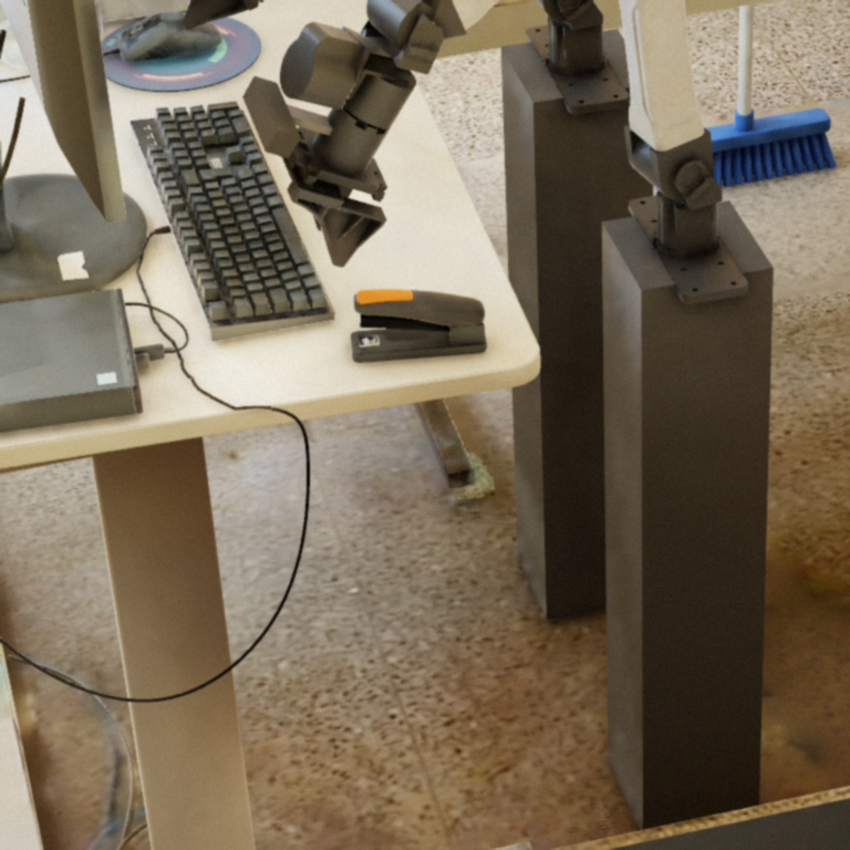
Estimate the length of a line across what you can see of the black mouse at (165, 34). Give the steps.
Real size ≈ 11.5 cm
Edges: (118, 40), (217, 28)
Size in the image = √((217 − 118)² + (40 − 28)²) = 100 px
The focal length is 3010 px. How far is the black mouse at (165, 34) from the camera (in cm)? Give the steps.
Distance = focal length × real size ÷ size in the image = 3010 × 11.5 ÷ 100 = 346.1 cm
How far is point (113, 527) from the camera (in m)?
2.984
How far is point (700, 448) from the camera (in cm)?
315.7
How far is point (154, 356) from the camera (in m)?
2.942
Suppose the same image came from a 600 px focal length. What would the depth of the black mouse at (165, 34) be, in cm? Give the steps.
Distance = focal length × real size ÷ size in the image = 600 × 11.5 ÷ 100 = 69.0 cm
